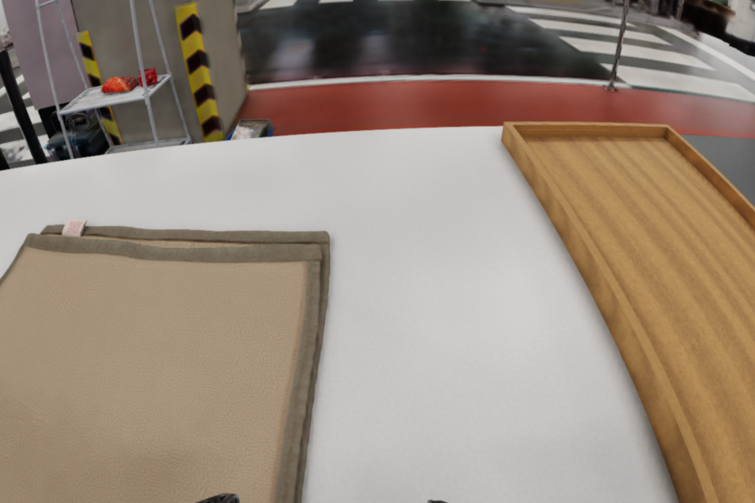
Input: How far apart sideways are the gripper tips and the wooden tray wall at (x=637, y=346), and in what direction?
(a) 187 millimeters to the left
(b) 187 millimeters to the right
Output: b
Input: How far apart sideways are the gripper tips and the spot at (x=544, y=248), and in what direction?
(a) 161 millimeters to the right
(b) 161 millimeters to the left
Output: a
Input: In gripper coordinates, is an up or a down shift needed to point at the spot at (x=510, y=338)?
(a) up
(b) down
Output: b
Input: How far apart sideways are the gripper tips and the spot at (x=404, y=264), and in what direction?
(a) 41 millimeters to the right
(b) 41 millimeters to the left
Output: a
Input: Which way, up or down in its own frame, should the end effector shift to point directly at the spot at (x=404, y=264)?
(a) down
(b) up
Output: b
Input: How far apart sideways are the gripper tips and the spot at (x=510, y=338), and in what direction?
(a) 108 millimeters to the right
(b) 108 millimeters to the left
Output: a
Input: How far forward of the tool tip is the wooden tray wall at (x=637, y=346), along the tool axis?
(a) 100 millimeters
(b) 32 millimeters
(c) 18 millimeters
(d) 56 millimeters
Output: a
